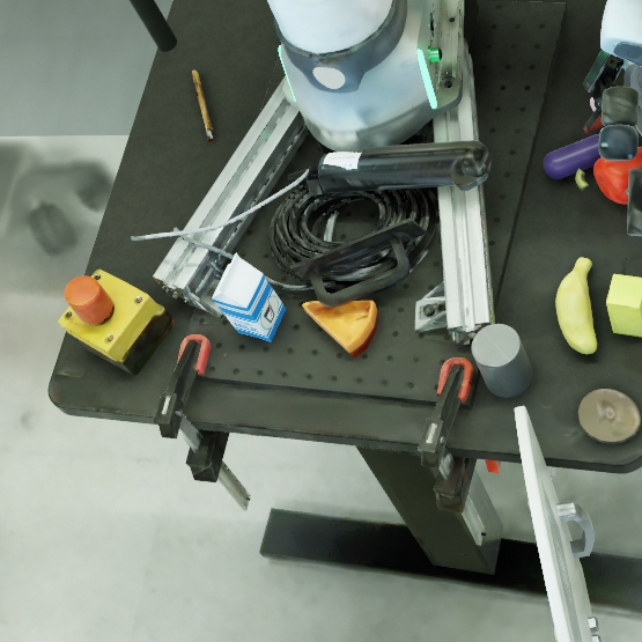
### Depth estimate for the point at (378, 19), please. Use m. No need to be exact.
1.3 m.

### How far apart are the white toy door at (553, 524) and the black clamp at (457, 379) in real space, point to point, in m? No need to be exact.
0.2 m.

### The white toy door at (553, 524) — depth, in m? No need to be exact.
1.2 m.

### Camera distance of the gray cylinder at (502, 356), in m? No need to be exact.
1.2 m.

